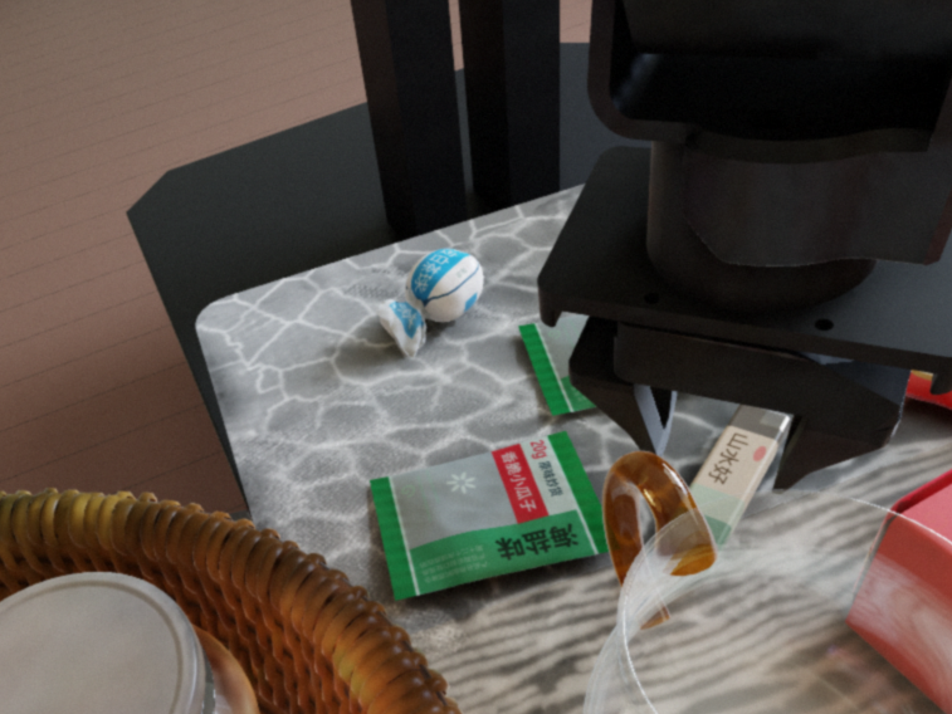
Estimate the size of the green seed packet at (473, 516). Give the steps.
Actual size ≈ 8.5 cm
Edges: (382, 538), (593, 489)
Size in the image = √((593 − 382)² + (538 − 489)²) = 217 px
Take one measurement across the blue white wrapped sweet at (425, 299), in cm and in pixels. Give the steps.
Actual size ≈ 5.6 cm
Edges: (388, 331), (475, 257)
Size in the image = √((475 − 388)² + (331 − 257)²) = 114 px
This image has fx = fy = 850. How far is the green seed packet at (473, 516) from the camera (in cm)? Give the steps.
Distance from the camera = focal length × actual size ÷ size in the image = 850 × 8.5 ÷ 217 = 33.3 cm
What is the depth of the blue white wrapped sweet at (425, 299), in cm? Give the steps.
Distance from the camera = focal length × actual size ÷ size in the image = 850 × 5.6 ÷ 114 = 41.8 cm
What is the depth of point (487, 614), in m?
0.308
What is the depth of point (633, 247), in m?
0.229
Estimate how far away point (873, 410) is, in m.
0.209
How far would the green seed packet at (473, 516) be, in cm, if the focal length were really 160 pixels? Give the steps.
Distance from the camera = focal length × actual size ÷ size in the image = 160 × 8.5 ÷ 217 = 6.3 cm
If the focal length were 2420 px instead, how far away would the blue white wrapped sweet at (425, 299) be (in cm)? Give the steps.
Distance from the camera = focal length × actual size ÷ size in the image = 2420 × 5.6 ÷ 114 = 118.9 cm
